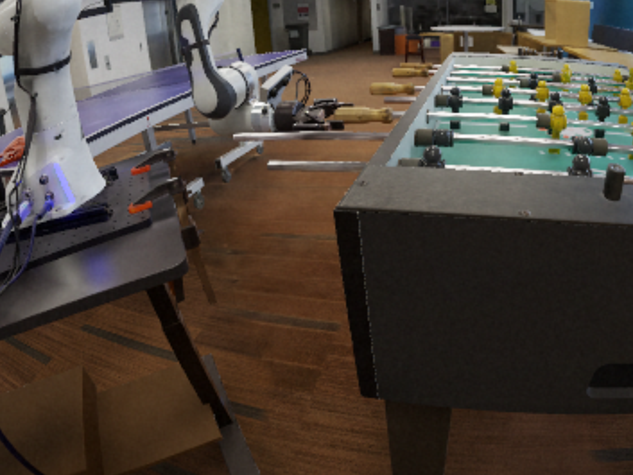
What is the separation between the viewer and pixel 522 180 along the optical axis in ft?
1.321

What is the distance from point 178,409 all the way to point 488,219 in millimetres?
951

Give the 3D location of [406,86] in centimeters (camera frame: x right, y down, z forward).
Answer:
(23.5, -41.0, 105.4)

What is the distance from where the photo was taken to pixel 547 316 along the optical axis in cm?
37.9

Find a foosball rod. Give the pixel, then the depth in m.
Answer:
(458,99), 0.877 m

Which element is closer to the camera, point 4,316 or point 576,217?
point 576,217

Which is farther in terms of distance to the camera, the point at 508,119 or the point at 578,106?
the point at 578,106

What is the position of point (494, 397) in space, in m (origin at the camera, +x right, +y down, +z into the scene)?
(0.219, 0.209, 0.468)

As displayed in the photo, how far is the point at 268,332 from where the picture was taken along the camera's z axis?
59.98 inches

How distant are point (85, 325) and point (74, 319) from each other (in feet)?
0.320

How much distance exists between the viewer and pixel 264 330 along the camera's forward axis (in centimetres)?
153.5

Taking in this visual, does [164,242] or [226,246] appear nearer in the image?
[164,242]

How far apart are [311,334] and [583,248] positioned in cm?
123.6

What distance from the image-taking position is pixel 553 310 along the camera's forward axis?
14.68 inches

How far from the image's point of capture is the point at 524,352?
16.28 inches

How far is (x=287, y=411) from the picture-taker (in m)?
1.199

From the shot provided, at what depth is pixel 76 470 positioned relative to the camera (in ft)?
2.431

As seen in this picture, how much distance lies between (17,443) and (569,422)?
1508 millimetres
